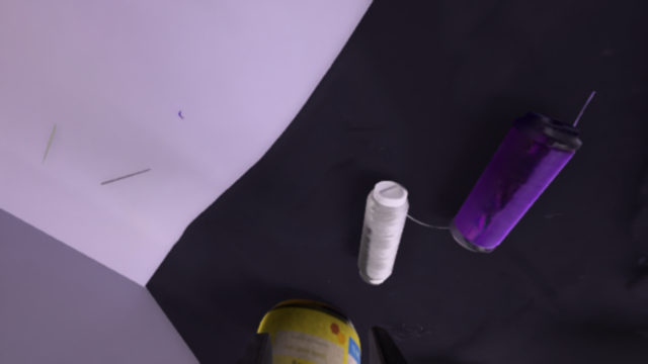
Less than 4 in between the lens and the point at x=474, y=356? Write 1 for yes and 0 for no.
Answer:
0
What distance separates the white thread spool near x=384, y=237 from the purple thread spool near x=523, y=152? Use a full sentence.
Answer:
Going straight from the white thread spool near x=384, y=237 to the purple thread spool near x=523, y=152 covers 2.4 in.
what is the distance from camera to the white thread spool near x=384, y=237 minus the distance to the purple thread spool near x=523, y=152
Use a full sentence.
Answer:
The extra depth of the white thread spool near x=384, y=237 over the purple thread spool near x=523, y=152 is 1.2 in.
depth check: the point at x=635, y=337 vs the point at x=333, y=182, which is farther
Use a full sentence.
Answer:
Depth comparison of the point at x=635, y=337 and the point at x=333, y=182: the farther is the point at x=635, y=337.
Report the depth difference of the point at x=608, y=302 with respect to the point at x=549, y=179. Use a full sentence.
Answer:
Behind the point at x=549, y=179, at a greater camera distance, sits the point at x=608, y=302, by 2.0 in.
